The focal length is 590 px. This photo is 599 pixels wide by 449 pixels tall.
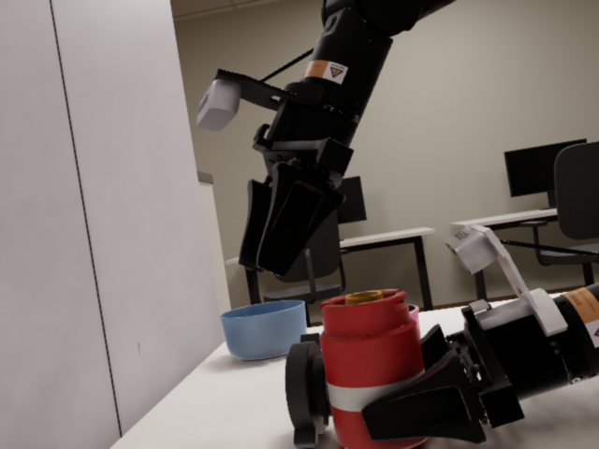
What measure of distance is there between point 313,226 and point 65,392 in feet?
0.768

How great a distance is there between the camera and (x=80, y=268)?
0.512 meters

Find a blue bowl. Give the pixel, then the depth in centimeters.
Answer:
(248, 325), 71.7 centimeters

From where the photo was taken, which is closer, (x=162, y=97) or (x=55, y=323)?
(x=55, y=323)

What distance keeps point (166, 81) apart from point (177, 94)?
1.92 inches

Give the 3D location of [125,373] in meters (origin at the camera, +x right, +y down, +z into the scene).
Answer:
(-0.168, 0.144, 0.570)

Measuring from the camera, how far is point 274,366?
0.689 meters

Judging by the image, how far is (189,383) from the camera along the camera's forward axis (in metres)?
0.668

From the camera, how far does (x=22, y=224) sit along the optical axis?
1.430ft

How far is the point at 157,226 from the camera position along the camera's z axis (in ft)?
2.371

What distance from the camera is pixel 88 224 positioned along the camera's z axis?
0.542 metres

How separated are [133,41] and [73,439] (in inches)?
19.24

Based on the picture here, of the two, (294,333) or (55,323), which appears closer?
(55,323)

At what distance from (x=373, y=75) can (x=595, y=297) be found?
8.92 inches

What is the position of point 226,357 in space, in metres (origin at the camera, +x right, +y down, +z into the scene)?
(-0.096, 0.177, 0.780)

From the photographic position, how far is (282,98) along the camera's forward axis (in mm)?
454

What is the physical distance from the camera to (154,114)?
30.69 inches

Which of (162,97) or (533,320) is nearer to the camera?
(533,320)
